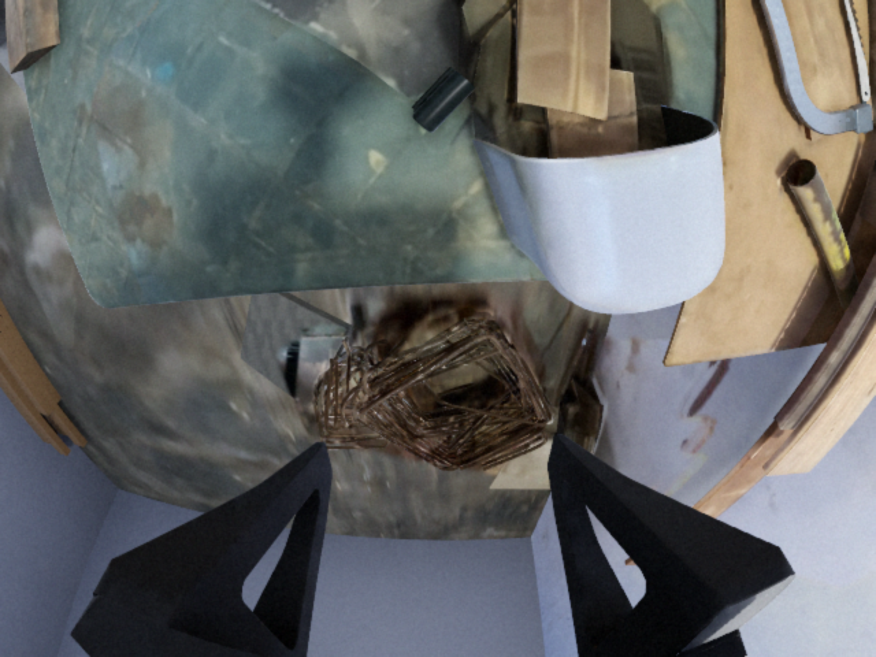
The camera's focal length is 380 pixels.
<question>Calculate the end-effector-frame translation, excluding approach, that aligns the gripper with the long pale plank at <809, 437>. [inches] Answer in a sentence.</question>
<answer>That's 13.7 inches right and 4.2 inches down.</answer>
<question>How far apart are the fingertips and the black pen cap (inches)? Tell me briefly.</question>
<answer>Approximately 6.3 inches.</answer>
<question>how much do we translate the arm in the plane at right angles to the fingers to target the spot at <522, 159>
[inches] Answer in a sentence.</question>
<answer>Slide 1.2 inches right and 3.3 inches up.</answer>
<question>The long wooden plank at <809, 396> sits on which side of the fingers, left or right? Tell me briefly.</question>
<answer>Right, that's it.</answer>
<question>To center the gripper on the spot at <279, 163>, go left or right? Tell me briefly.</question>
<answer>Looks like left.</answer>
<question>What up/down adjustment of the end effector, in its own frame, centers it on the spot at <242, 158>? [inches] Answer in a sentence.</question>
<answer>In gripper coordinates, the vertical correction needed to align with the spot at <242, 158> is 3.7 inches up.</answer>
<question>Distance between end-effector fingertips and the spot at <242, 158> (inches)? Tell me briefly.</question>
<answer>7.6 inches in a straight line.</answer>
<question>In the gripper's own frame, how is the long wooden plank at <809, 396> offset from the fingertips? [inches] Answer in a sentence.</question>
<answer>It's 12.4 inches right, 2.3 inches down and 3.2 inches forward.</answer>
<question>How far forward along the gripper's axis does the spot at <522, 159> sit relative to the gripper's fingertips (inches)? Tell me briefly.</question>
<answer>Roughly 2.4 inches.</answer>
